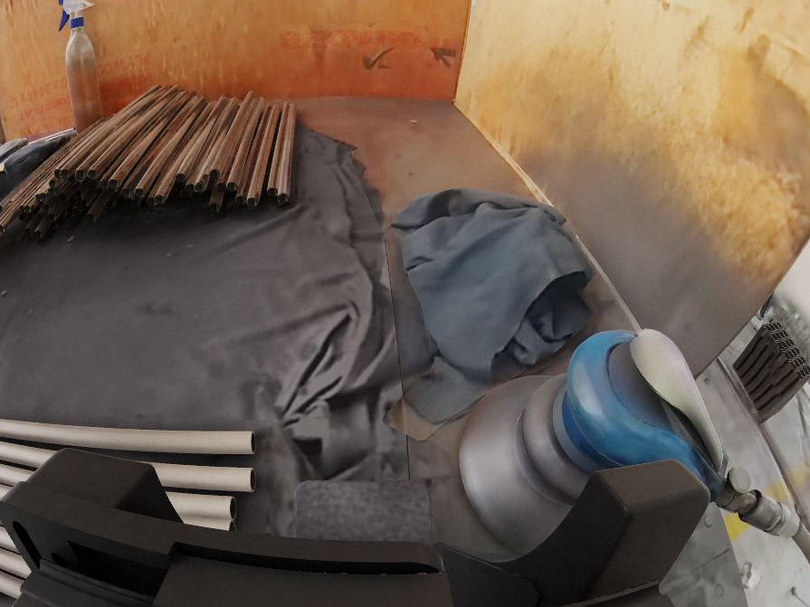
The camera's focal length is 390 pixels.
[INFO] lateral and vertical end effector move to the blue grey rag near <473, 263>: 7.9 cm to the right and 9.2 cm up
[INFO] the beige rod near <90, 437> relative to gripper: 16.5 cm to the left, 0.9 cm up and 5.4 cm forward
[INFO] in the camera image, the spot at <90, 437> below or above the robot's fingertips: above
